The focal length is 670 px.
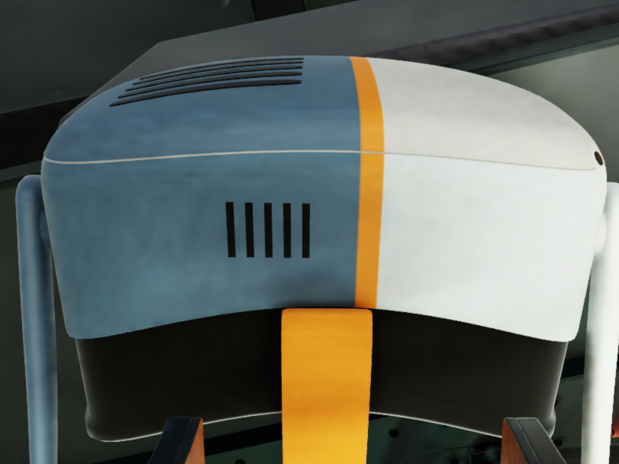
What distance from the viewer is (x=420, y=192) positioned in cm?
17.5

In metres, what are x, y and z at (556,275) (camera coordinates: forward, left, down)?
(0.193, -0.072, 0.013)

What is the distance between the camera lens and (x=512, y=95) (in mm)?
211

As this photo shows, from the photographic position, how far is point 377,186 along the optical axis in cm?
17.4

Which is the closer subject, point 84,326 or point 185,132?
point 185,132

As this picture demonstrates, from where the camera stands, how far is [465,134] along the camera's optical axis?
0.17 metres

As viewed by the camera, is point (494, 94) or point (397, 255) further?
point (494, 94)

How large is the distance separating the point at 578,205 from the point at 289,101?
0.09m

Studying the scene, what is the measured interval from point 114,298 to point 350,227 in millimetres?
72

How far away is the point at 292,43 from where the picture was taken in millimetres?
354

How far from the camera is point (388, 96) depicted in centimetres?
18.7

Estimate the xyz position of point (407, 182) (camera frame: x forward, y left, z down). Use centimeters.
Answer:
(17.4, -2.5, -1.3)

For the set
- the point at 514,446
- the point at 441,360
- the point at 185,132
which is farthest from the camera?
the point at 441,360

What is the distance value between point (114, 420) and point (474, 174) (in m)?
0.14

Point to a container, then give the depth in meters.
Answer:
(298, 207), 0.177 meters

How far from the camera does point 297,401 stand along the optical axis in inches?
7.50

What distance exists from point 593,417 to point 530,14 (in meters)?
0.17

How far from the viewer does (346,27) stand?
36.8 centimetres
